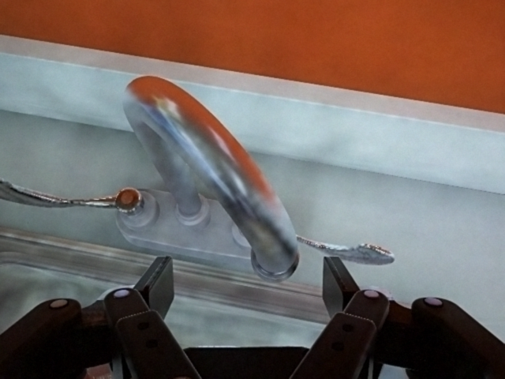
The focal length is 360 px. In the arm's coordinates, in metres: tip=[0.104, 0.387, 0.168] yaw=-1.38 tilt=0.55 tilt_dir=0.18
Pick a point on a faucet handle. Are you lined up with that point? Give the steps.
Faucet handle: at (129, 208)
Spot straight below the gripper: (248, 295)
Offset right in the image ~ -0.096 m
Offset up in the image ~ 0.062 m
Image right, in the arm's axes = (cos(yaw), sin(yaw)) = (cos(-1.38), sin(-1.38)) = (0.190, -0.982)
Image up, in the arm's axes = (-sin(yaw), cos(yaw)) = (0.982, 0.190)
Move = offset right * image right + offset up * image up = -0.096 * (0.190, -0.982) + 0.062 * (0.982, 0.190) = (0.043, 0.106) m
Goal = tip + move = (0.104, 0.387) + (0.043, 0.106) = (0.147, 0.493) m
Length of the move = sqrt(0.043**2 + 0.106**2) = 0.114 m
Lined up (within 0.02 m)? 0.114 >= 0.02, so no
